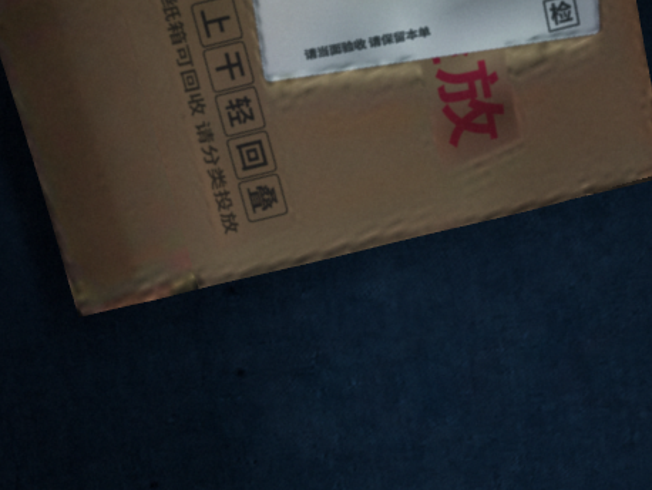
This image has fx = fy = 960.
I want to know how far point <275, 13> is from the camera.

282 millimeters

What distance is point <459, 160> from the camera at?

287 millimeters

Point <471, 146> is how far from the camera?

286 millimeters

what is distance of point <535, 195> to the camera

289 millimeters

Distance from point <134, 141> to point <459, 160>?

97 millimeters

